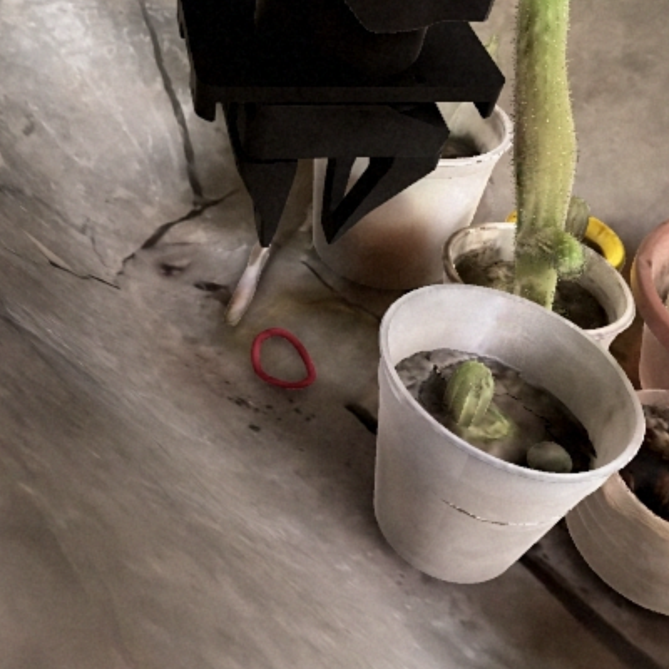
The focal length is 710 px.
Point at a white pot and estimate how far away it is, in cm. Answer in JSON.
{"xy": [445, 457], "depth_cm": 25.8}
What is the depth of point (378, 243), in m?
0.47
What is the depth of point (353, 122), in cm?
23.1
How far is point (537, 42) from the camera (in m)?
0.31
